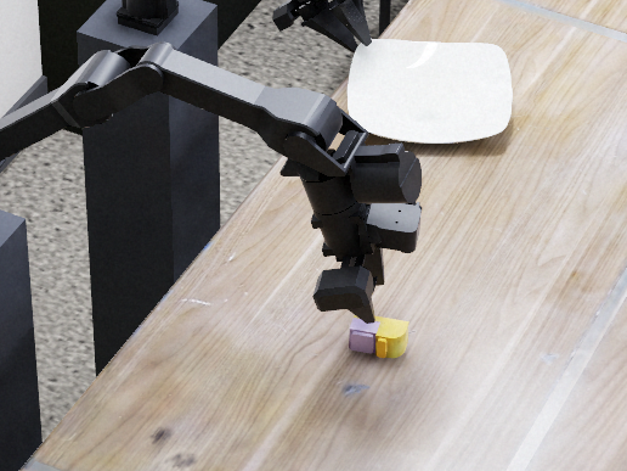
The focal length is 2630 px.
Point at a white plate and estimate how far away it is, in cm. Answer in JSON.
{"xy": [419, 73], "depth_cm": 344.1}
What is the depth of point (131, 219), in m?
3.691
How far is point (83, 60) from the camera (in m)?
3.557
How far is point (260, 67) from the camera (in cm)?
489.4
